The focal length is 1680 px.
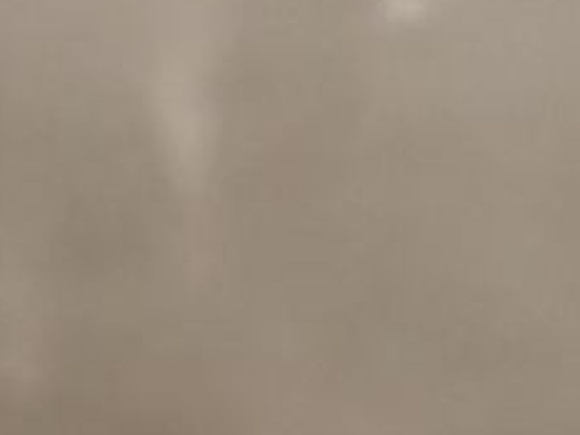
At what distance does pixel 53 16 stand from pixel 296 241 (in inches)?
0.88

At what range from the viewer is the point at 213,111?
0.379 ft

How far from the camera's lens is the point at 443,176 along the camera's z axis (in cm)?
11.5

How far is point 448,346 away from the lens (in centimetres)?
11.8

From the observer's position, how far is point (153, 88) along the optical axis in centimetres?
11.5

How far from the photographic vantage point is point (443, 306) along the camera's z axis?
11.8cm

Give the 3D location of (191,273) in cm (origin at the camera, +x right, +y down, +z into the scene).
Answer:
(-0.7, 0.4, 11.9)

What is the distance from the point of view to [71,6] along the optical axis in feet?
0.38

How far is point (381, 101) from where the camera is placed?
0.374 feet

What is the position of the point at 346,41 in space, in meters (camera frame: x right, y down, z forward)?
(0.004, -0.012, 0.113)

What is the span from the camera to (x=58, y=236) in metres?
0.12

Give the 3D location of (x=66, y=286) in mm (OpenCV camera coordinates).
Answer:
(-16, 5, 120)

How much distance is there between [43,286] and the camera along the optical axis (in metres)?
0.12
